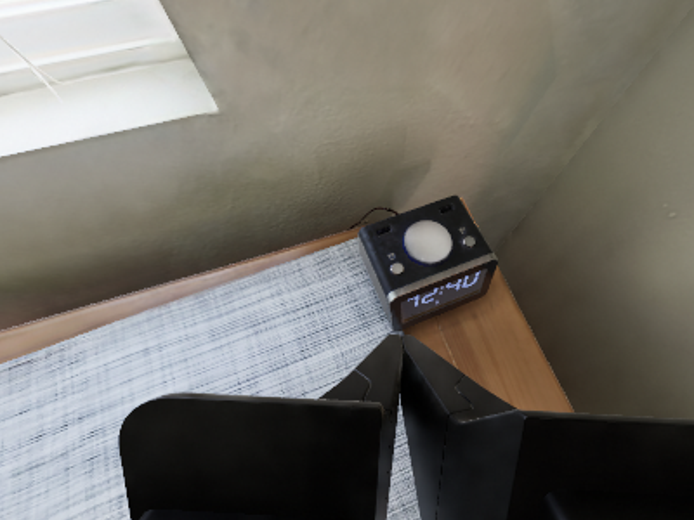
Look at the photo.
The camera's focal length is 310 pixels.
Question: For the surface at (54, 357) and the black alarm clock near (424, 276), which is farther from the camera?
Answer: The surface at (54, 357)

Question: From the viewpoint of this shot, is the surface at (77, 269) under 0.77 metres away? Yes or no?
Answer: Yes

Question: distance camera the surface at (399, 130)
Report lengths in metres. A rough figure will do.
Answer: ~0.33 metres

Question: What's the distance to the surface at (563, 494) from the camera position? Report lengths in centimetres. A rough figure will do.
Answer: ~3 centimetres

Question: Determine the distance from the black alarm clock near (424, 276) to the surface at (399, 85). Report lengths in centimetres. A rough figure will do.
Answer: ~18 centimetres

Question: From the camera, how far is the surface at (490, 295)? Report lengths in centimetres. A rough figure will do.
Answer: ~29 centimetres

